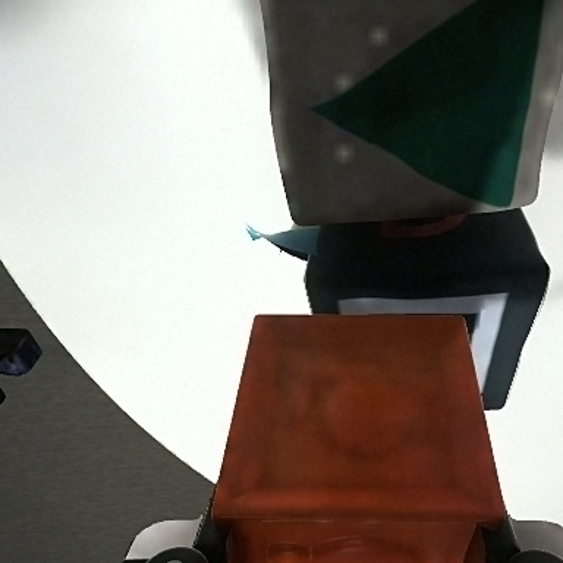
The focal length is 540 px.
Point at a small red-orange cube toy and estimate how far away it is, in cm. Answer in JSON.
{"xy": [324, 465], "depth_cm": 10.8}
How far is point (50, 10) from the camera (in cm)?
19.6
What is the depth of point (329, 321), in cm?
13.5
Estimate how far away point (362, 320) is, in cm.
13.5
